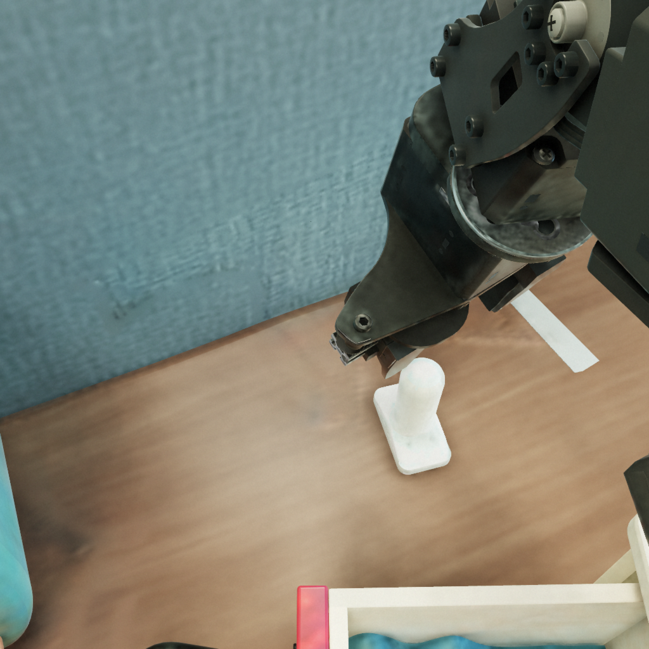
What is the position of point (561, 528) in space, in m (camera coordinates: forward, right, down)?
(0.324, 0.108, 0.092)

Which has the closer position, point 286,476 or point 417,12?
point 417,12

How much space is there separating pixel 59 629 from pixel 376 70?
0.870 feet

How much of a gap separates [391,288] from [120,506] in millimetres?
184

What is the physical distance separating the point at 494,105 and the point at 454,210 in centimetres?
3.6

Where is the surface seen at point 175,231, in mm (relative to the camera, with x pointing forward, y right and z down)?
(314, -65, -41)

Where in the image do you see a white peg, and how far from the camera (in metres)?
[416, 436], 0.338 metres

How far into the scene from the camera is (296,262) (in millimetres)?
367

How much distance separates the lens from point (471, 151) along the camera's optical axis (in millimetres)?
162

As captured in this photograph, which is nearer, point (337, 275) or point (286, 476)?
point (286, 476)

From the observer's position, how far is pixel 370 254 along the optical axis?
390 mm

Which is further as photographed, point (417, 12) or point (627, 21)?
point (417, 12)

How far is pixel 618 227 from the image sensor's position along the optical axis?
0.084 meters

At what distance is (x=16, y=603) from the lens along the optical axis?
258 mm

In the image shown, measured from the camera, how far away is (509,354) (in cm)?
38.0

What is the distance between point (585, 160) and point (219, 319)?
0.301 m

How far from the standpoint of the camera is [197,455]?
0.343 meters

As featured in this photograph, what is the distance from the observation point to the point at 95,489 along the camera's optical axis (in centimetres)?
33.2
